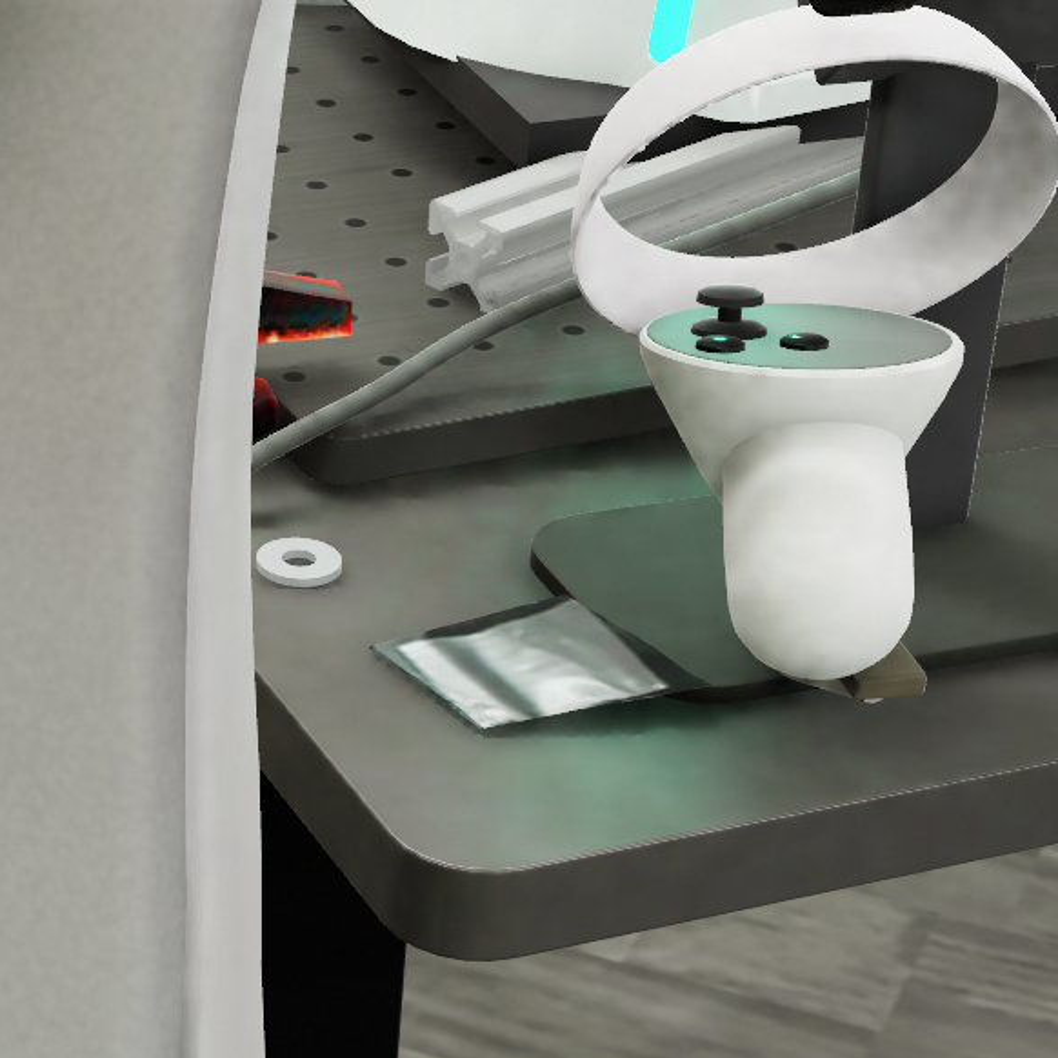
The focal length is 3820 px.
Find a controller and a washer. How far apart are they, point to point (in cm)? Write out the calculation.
Controller: at (766, 373), depth ≈ 75.7 cm
Washer: at (322, 555), depth ≈ 85.3 cm
Gap in the image plane ≈ 9.4 cm
Depth gap = 85.3 - 75.7 = 9.6 cm
Total distance = √(gap in the image plane² + depth gap²) = √(9.4² + 9.6²) = 13.4 cm
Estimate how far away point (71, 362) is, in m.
0.51
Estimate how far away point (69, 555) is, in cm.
51.2
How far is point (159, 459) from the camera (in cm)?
51.0
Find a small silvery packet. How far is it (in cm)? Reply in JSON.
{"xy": [564, 642], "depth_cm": 81.8}
